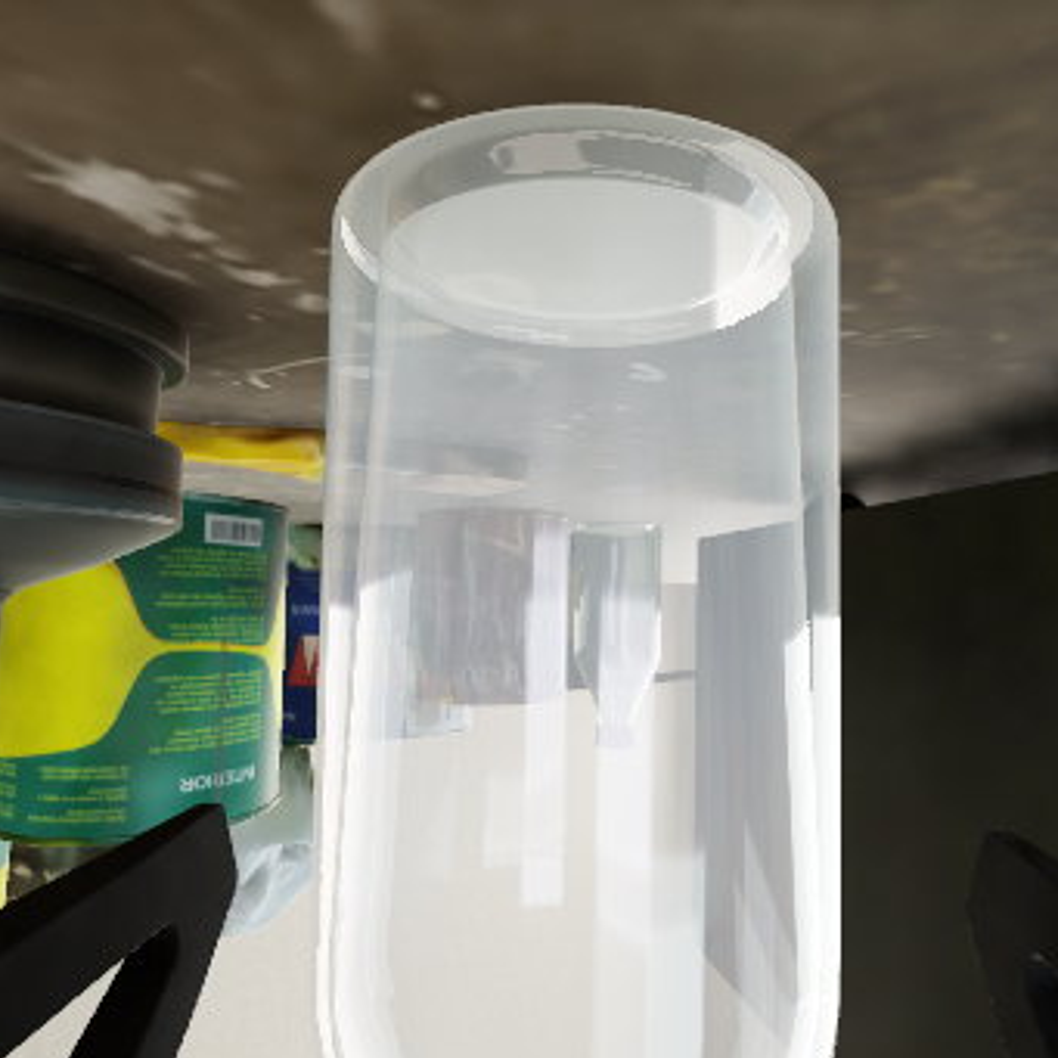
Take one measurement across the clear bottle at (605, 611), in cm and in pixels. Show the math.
Actual size ~ 5.9 cm
Endpoints: (319, 611), (837, 611)
Apparent size = 837 - 319 = 518 px
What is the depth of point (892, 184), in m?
0.12
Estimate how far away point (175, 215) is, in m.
0.13
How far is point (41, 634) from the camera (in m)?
0.46
